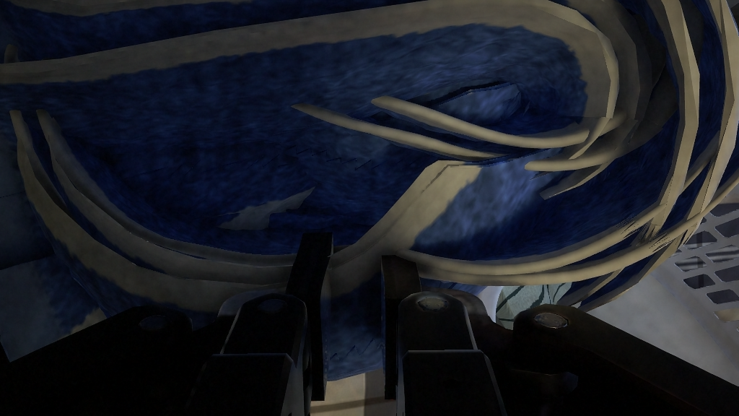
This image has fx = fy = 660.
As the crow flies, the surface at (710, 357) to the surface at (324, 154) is 100 cm.
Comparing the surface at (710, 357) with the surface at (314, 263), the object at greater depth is the surface at (710, 357).
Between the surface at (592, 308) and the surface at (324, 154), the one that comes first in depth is the surface at (592, 308).
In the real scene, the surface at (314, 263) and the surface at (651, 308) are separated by 97 cm, point to point.
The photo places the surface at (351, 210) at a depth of 20 cm.
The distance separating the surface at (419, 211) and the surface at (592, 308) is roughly 4 cm.
